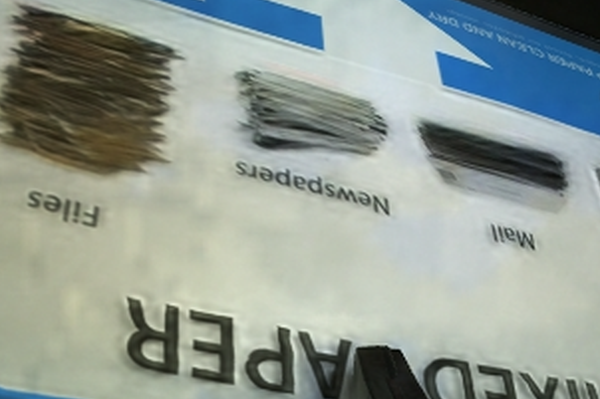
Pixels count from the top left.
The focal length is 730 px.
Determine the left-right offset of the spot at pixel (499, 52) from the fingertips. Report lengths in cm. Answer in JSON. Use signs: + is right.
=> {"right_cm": 7.2}
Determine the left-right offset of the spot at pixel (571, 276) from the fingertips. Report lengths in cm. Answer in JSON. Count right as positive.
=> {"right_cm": 7.3}
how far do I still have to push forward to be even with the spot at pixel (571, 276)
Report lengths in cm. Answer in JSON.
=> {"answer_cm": 6.5}
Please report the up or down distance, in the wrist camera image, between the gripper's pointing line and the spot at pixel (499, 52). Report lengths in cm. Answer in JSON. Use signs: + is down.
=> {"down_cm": -7.0}
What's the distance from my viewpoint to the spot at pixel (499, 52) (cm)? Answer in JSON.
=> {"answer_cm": 29.5}
